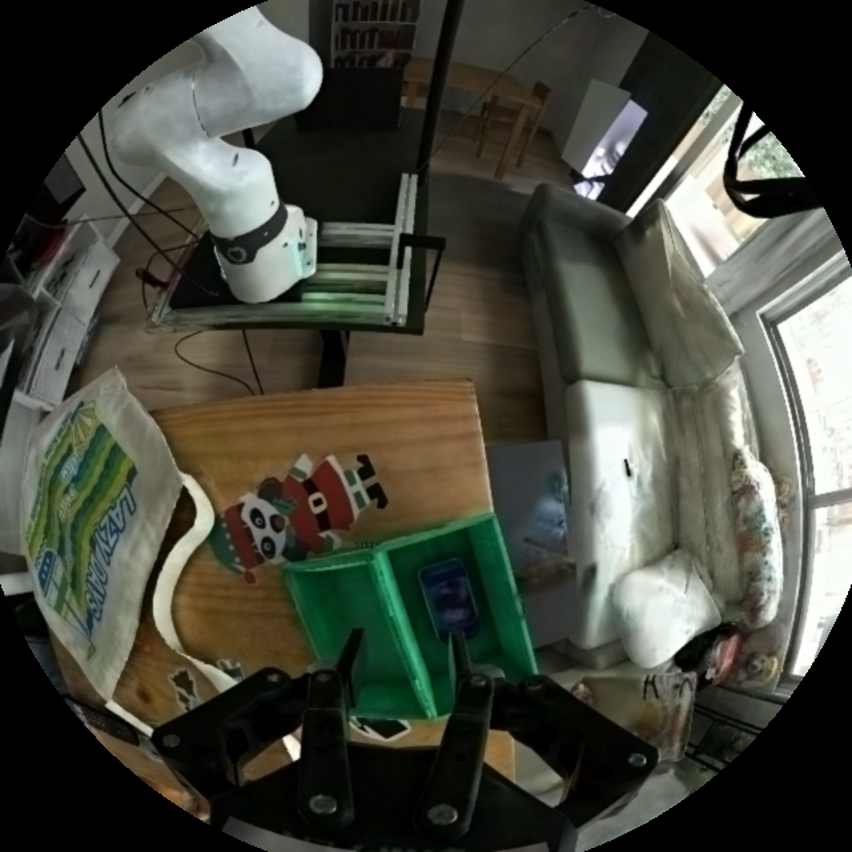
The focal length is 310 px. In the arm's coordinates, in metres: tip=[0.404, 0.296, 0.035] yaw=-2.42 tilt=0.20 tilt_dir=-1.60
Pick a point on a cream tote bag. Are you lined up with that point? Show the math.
Cream tote bag: at (92, 523)
Where the gripper would land: (399, 602)
Error right in the image ≈ -0.308 m
Error up in the image ≈ 0.021 m
Image right, in the arm's axes = (cos(yaw), sin(yaw)) = (cos(-2.42), sin(-2.42)) = (-0.751, -0.661)
Image up, in the arm's axes = (-sin(yaw), cos(yaw)) = (0.661, -0.751)
Move = error right * image right + error up * image up = -0.308 * (-0.751, -0.661) + 0.021 * (0.661, -0.751) = (0.245, 0.188) m
Goal = tip + move = (0.404, 0.296) + (0.245, 0.188) = (0.649, 0.484) m
Length of the move = sqrt(0.245^2 + 0.188^2) = 0.309 m
Lined up (within 0.02 m)? 0.309 >= 0.02, so no
